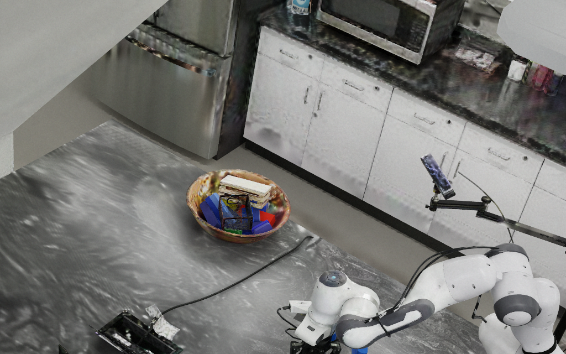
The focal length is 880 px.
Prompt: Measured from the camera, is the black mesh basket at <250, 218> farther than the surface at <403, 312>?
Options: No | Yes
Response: Yes

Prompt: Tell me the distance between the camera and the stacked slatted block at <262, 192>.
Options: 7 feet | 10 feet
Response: 10 feet

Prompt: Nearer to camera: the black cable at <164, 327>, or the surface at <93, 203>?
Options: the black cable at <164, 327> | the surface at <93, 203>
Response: the black cable at <164, 327>

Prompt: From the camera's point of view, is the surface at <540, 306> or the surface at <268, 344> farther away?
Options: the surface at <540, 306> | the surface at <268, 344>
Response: the surface at <268, 344>

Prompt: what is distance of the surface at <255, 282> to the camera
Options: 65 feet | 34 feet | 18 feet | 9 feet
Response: 9 feet

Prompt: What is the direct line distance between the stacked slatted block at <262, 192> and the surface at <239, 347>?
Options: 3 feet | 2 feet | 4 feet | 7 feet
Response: 2 feet

